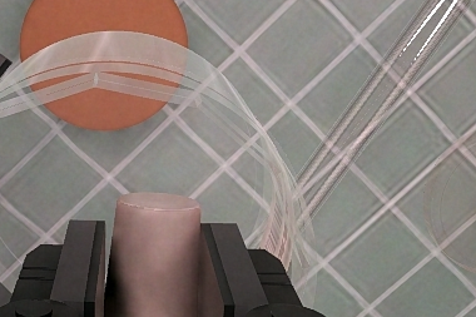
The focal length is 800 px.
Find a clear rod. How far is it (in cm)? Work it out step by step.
Location: (403, 57)
Edge pixels: (362, 86), (393, 109)
Size in the image = sqrt((393 - 362)^2 + (109 - 86)^2) = 39 px
Physical size: about 1.9 cm
Depth = focal length * physical size / size in the image = 800 * 1.9 / 39 = 39.0 cm
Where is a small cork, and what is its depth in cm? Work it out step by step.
Location: (148, 247)
Edge pixels: (107, 272), (198, 274)
Size in the image = sqrt((198 - 107)^2 + (274 - 272)^2) = 91 px
Physical size: about 1.7 cm
Depth = focal length * physical size / size in the image = 800 * 1.7 / 91 = 14.9 cm
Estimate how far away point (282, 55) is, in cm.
41.1
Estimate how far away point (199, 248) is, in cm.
15.0
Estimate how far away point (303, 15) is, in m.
0.41
